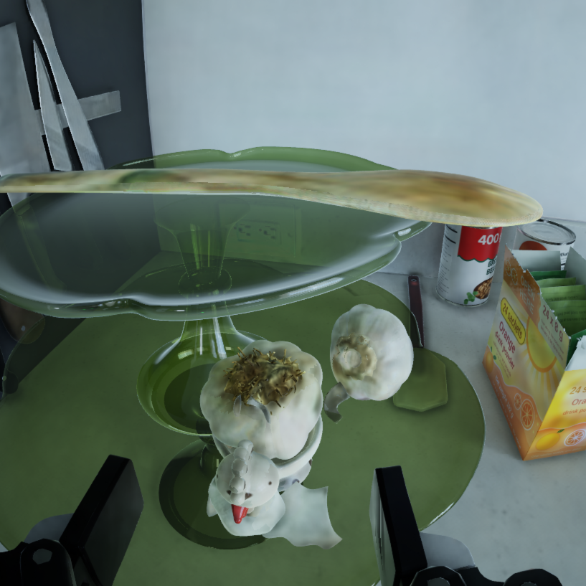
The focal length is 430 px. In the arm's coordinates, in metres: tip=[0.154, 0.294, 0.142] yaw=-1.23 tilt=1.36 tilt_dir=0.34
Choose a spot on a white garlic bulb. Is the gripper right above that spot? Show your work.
White garlic bulb: pixel (272, 375)
Spot straight below the gripper: (270, 560)
Error right in the image: about 0.002 m
Error up in the image: about 0.046 m
Image right, in the arm's axes = (cos(yaw), sin(yaw)) = (cos(-1.23), sin(-1.23)) = (0.334, -0.942)
Image up, in the arm's axes = (-sin(yaw), cos(yaw)) = (0.942, 0.334)
Move = error right * image right + error up * image up = 0.002 * (0.334, -0.942) + 0.046 * (0.942, 0.334) = (0.044, 0.013) m
Target = tip + move = (0.154, 0.294) + (0.044, 0.013) = (0.198, 0.307) m
Distance to move = sqrt(0.044^2 + 0.013^2) = 0.046 m
Lined up (within 0.02 m)? 0.046 >= 0.02, so no
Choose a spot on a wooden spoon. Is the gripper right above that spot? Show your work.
Wooden spoon: pixel (374, 196)
Spot straight below the gripper: (270, 560)
Error right in the image: about 0.041 m
Error up in the image: about 0.074 m
Image right, in the arm's axes = (cos(yaw), sin(yaw)) = (cos(-1.23), sin(-1.23)) = (0.334, -0.942)
Image up, in the arm's axes = (-sin(yaw), cos(yaw)) = (0.942, 0.334)
Move = error right * image right + error up * image up = 0.041 * (0.334, -0.942) + 0.074 * (0.942, 0.334) = (0.083, -0.014) m
Target = tip + move = (0.154, 0.294) + (0.083, -0.014) = (0.237, 0.280) m
Distance to move = sqrt(0.083^2 + (-0.014)^2) = 0.084 m
Lined up (within 0.02 m)? 0.084 >= 0.02, so no
